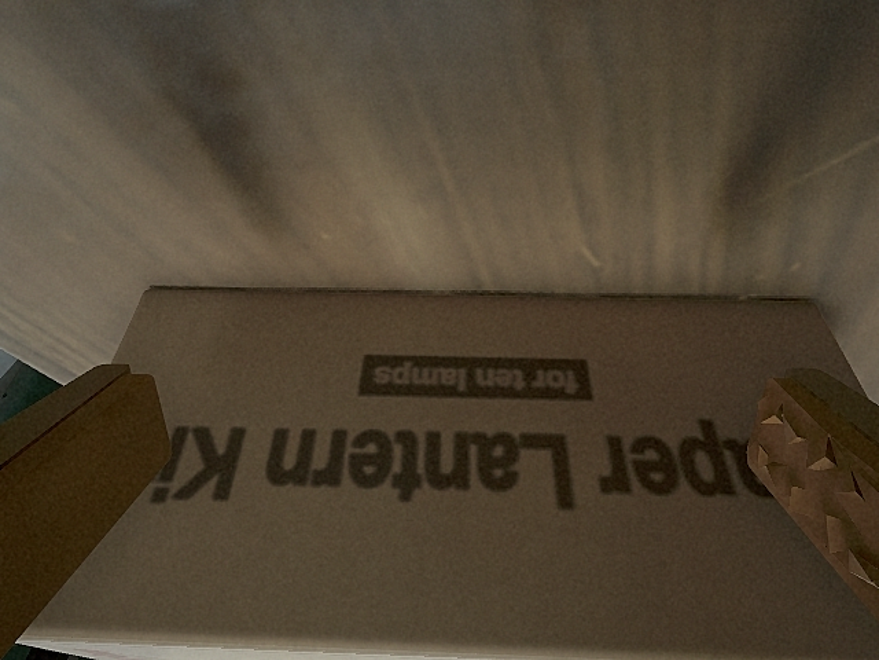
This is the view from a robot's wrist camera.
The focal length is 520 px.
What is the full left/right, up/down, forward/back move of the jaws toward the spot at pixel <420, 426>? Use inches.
Travel 0.2 inches to the left, 0.6 inches down and 0.8 inches forward.
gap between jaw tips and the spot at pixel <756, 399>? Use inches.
roughly 2.4 inches
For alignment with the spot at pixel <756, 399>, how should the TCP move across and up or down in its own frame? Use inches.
The sideways and vertical offset from the gripper's axis to the spot at pixel <756, 399> is 2.1 inches to the right and 0.5 inches down.
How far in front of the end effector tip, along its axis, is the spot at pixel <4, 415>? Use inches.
Approx. 10.1 inches.
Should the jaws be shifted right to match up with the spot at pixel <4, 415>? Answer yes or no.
no
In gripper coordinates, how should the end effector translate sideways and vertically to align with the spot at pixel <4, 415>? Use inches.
The in-plane displacement from the gripper axis to the spot at pixel <4, 415> amounts to 12.8 inches to the left and 6.5 inches down.
